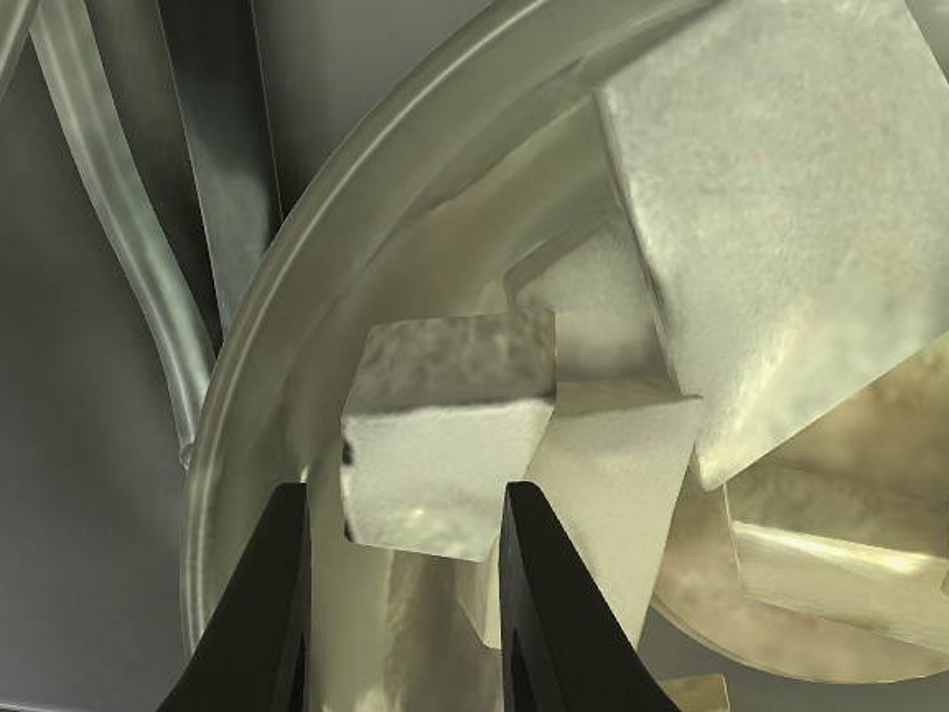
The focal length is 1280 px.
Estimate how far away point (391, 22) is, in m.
0.213
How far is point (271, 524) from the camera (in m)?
0.125
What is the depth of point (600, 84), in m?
0.164
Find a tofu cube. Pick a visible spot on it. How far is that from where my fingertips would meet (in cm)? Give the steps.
Where the fingertips would meet: pixel (405, 518), depth ≈ 13.9 cm
Tofu cube: pixel (440, 482), depth ≈ 17.0 cm
Forward = object depth - fingertip depth = 17.0 - 13.9 = 3.1 cm
Right of the fingertips ≈ 0.5 cm
Down from the fingertips ≈ -0.1 cm
Straight-line distance = sqrt(forward^2 + right^2 + down^2) = sqrt(3.1^2 + 0.5^2 + (-0.1)^2) = 3.1 cm
